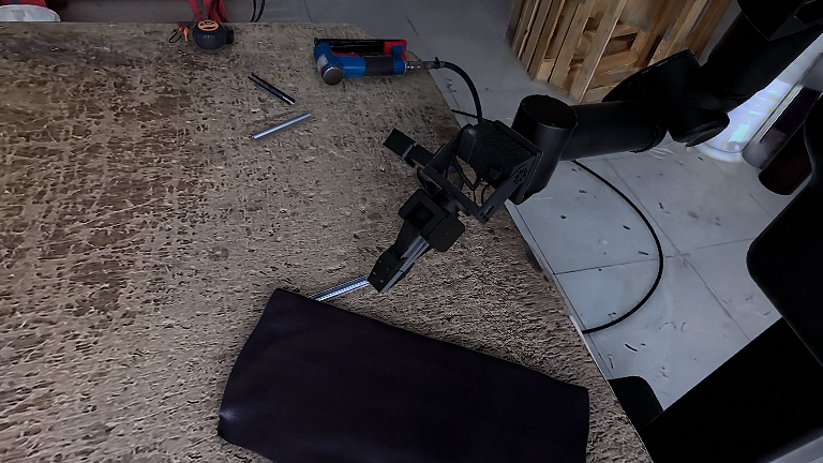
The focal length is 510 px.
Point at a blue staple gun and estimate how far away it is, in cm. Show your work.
Position in the image: (335, 58)
Opposite edges: (315, 61), (444, 63)
Size in the image = √((444 - 315)² + (63 - 61)²) = 129 px
True size ≈ 28.2 cm
Depth = focal length · true size / size in the image = 510 · 28.2 / 129 = 111.5 cm
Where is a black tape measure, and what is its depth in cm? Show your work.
Position in the image: (210, 30)
Opposite edges: (192, 34), (233, 34)
Size in the image = 233 - 192 = 41 px
True size ≈ 7.9 cm
Depth = focal length · true size / size in the image = 510 · 7.9 / 41 = 98.3 cm
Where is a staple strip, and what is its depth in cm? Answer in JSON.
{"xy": [333, 293], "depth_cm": 70.8}
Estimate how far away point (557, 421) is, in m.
0.61
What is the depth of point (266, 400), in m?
0.57
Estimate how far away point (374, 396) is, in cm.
59.8
